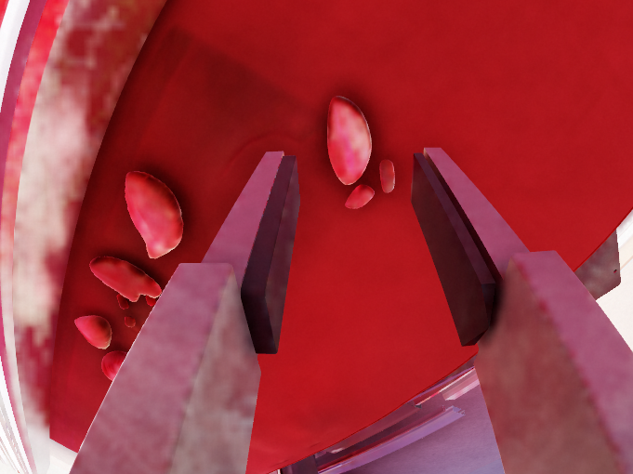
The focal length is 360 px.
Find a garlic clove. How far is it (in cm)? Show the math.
Pixel: (351, 154)
Opposite edges: (327, 140), (370, 140)
Size in pixels = 370 - 327 = 43 px
Actual size: about 1.3 cm
Distance = focal length * actual size / size in pixels = 360 * 1.3 / 43 = 10.9 cm
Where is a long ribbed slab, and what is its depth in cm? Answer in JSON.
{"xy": [79, 75], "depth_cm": 7.5}
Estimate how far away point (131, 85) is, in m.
0.108
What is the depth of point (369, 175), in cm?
12.5
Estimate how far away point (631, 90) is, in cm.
10.1
